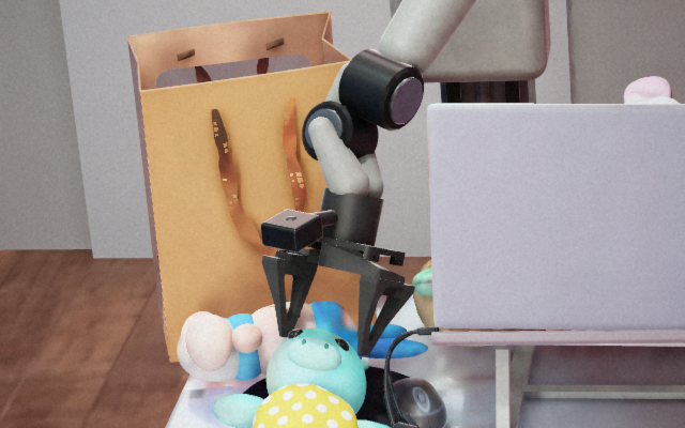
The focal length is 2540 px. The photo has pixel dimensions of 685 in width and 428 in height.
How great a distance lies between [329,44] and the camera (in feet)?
8.349

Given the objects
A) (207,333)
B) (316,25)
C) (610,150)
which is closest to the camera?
(610,150)

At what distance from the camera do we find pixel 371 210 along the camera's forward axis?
2.369 meters

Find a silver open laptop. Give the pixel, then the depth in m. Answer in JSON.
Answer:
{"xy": [575, 247], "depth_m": 2.285}

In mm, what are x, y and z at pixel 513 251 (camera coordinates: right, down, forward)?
(154, 34, 2294)

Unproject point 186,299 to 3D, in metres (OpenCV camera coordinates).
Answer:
(-0.157, 0.086, 2.563)

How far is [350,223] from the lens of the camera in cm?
236.1

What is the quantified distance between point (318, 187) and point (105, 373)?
5.940 ft

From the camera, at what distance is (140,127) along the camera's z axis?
2.632m

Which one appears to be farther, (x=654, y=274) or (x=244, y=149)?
(x=244, y=149)

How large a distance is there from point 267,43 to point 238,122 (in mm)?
171

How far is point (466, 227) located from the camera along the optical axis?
7.524 ft

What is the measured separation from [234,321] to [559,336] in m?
0.332

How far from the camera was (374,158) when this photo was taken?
2405 millimetres

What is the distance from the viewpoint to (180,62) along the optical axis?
8.636 feet

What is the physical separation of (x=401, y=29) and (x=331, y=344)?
0.301 metres

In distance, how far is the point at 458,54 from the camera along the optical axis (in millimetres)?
2781

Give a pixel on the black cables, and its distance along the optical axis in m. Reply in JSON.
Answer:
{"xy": [397, 339], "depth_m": 2.368}
